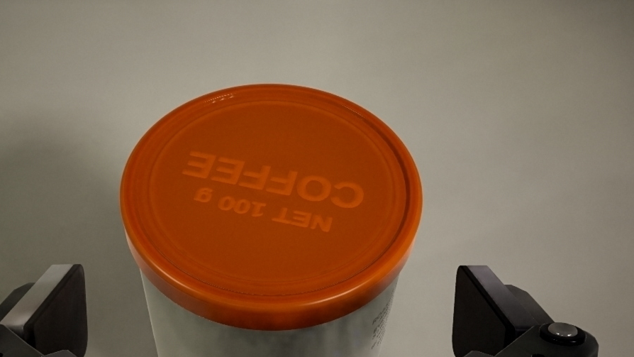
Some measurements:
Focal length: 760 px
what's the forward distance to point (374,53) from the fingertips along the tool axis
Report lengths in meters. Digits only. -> 0.268
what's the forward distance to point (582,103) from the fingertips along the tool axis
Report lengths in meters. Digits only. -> 0.235
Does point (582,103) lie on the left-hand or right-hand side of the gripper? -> right
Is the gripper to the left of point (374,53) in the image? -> yes
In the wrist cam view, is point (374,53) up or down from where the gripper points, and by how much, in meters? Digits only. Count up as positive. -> +0.037
